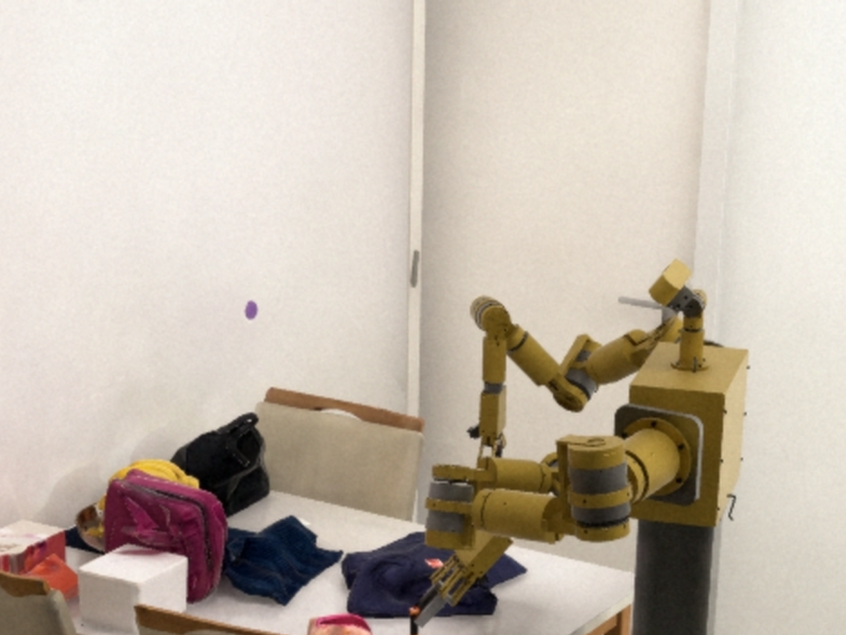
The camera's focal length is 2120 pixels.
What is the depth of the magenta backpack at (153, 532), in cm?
437.6
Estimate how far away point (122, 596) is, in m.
4.08
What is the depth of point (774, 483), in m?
5.39
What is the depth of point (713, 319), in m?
5.31
